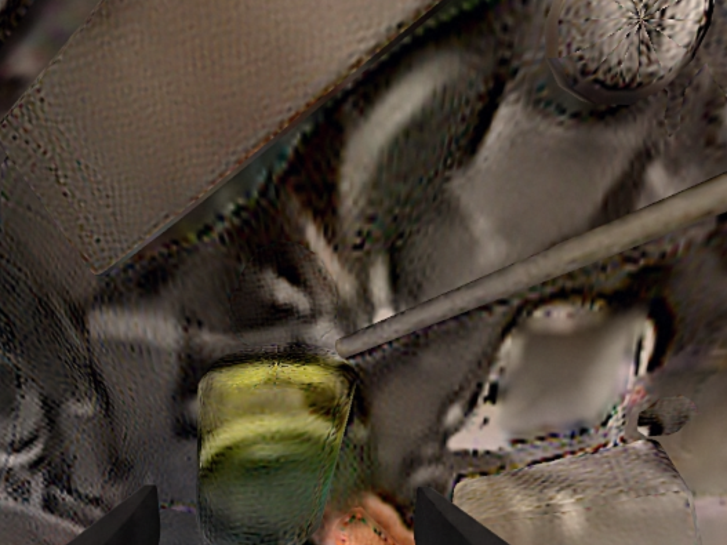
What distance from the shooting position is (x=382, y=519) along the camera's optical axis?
0.503ft

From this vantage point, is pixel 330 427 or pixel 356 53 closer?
pixel 356 53

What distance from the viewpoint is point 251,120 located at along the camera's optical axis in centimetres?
8.6

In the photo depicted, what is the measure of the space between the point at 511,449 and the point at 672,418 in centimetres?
4.4

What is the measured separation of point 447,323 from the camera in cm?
12.9

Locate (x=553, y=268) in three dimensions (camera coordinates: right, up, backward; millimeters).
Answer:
(33, 1, -98)

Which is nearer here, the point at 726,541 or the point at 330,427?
the point at 330,427

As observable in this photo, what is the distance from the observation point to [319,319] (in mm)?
146

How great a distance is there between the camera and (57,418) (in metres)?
0.153

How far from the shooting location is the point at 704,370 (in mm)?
142

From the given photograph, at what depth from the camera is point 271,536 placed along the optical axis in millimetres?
109

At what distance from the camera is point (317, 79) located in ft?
0.272

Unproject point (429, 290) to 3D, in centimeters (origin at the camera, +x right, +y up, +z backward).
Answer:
(1.5, -0.5, -12.9)

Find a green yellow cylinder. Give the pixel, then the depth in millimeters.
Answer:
[250, 502], 106 millimeters

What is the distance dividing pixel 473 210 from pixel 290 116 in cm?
5.5

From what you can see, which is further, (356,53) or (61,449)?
(61,449)

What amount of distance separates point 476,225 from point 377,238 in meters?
0.023

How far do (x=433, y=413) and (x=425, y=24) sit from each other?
0.107 meters
